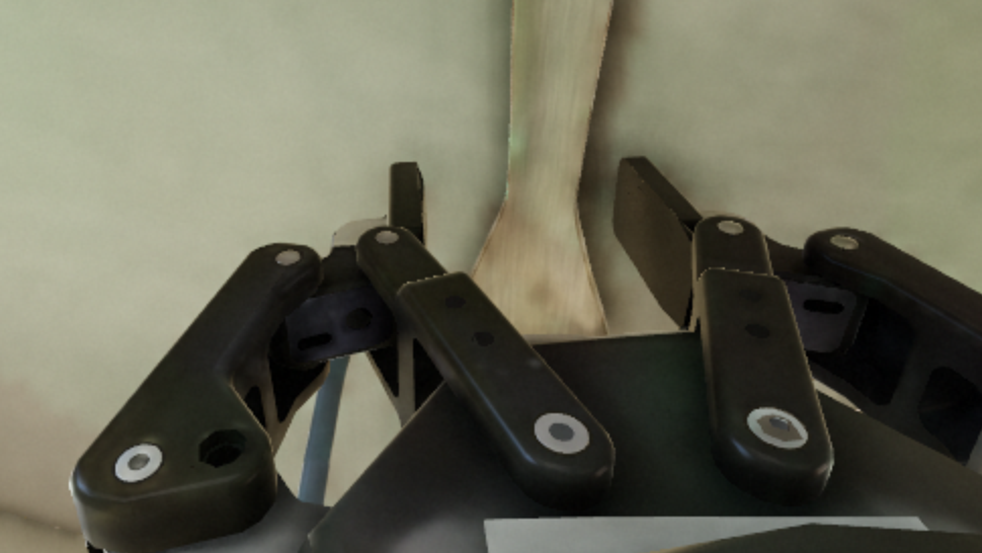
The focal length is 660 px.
Q: Tell me how to nudge the arm so it's aiming right at the wooden spoon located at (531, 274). Measure in cm. Return JSON. Positive means right and up.
A: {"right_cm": 0.8, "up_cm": -3.0}
Q: In gripper-forward terms, how far away is the wooden spoon from the tips in cm? Return JSON.
A: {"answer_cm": 0.6}
